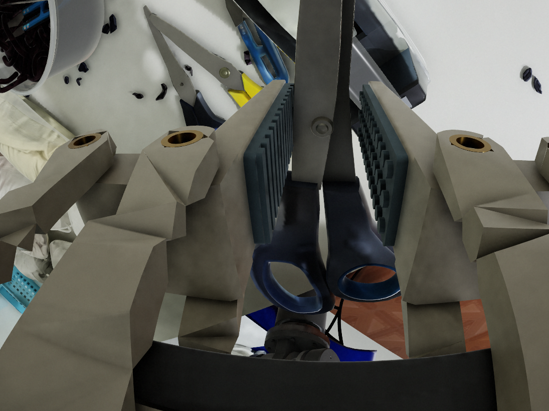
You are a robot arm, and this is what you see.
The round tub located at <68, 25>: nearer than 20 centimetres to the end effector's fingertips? No
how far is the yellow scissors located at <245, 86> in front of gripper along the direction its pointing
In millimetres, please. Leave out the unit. 171
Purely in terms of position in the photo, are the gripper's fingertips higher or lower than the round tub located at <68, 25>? Lower
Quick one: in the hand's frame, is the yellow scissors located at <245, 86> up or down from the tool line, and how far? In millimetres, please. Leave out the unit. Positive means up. -29
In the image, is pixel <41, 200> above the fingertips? No
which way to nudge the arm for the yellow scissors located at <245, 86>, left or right left
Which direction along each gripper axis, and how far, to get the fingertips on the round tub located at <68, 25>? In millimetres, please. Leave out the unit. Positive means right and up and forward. -225, 51, 129
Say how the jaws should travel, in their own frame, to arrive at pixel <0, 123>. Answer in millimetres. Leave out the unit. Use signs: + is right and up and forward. -413, -37, 144
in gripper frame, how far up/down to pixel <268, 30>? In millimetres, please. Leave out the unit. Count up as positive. 22
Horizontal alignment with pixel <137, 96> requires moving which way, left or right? left
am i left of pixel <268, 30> No
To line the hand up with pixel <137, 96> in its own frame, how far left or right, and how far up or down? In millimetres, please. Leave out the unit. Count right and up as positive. -197, -36
